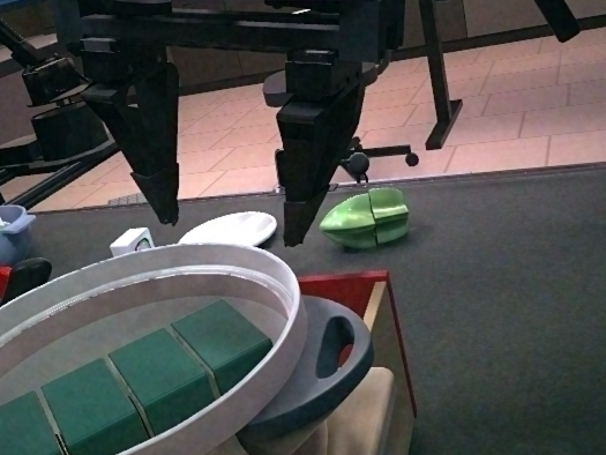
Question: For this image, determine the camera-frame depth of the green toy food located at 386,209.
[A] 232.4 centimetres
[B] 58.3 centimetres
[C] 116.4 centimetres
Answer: B

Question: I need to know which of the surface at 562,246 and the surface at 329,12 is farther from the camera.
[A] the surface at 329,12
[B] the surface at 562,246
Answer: B

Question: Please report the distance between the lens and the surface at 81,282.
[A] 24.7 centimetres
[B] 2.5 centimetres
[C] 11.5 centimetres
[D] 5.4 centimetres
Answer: A

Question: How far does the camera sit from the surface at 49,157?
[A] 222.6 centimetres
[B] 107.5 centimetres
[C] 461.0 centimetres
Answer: B

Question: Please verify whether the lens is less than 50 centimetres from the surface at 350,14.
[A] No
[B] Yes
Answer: B

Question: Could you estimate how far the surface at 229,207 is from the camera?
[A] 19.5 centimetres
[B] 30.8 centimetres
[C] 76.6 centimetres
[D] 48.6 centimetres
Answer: C

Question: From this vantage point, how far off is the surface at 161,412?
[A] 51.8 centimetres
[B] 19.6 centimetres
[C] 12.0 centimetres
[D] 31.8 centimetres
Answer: B

